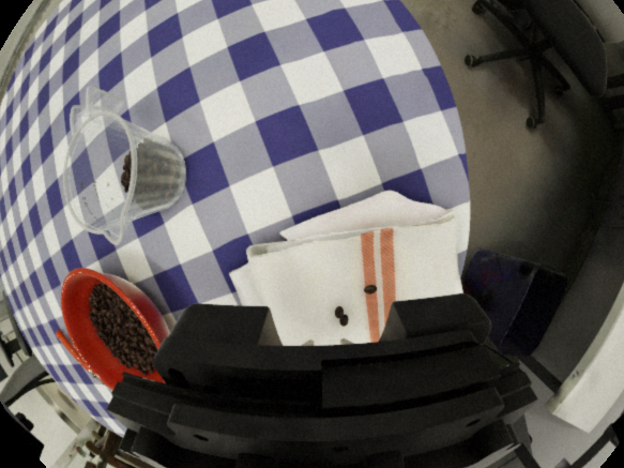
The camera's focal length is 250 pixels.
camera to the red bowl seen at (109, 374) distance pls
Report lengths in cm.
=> 20.4 cm, roughly.
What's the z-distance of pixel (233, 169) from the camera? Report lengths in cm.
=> Maybe 20.3 cm.
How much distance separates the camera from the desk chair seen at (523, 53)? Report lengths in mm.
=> Roughly 619 mm from the viewpoint.
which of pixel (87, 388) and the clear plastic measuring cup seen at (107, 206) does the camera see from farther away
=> Pixel (87, 388), I'd say.
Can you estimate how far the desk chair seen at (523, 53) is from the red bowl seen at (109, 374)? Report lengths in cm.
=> I'd say 157.1 cm.
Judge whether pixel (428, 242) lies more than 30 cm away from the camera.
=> No.
